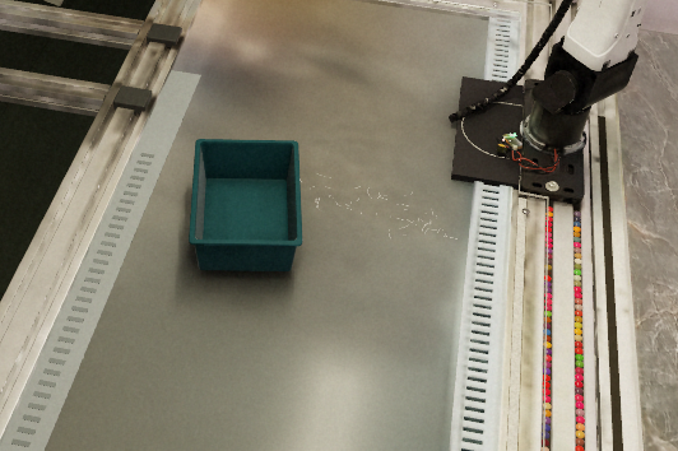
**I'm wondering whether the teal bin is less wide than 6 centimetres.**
nope

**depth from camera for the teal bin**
107.1 centimetres

